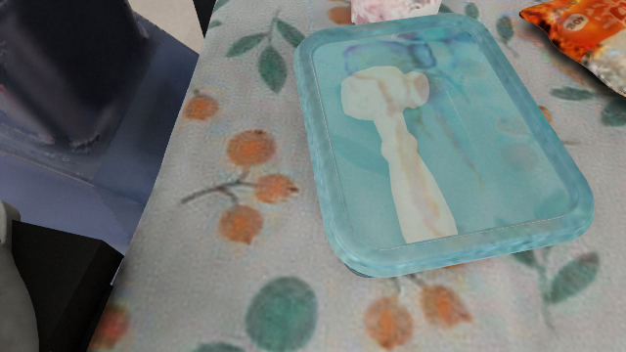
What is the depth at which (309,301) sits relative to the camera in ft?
0.58

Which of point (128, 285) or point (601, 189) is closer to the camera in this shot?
point (128, 285)

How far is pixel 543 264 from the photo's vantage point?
7.34 inches

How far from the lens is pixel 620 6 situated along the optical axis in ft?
0.83

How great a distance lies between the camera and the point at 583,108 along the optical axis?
0.24m

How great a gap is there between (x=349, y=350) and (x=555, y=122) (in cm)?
19.2

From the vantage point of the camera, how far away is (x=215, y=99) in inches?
9.46

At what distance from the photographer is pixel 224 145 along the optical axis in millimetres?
222

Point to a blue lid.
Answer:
[470, 189]

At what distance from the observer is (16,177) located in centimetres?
39.5

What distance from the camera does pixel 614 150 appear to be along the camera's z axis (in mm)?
223

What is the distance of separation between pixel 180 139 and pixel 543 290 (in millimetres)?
216

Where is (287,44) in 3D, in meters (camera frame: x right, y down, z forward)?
(-0.019, -0.097, 0.268)

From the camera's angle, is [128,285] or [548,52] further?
[548,52]

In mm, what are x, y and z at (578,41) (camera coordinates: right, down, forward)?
(181, -92, 247)

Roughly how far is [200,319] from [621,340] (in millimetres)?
197

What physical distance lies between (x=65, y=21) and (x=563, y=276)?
436mm

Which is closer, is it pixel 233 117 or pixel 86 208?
pixel 233 117
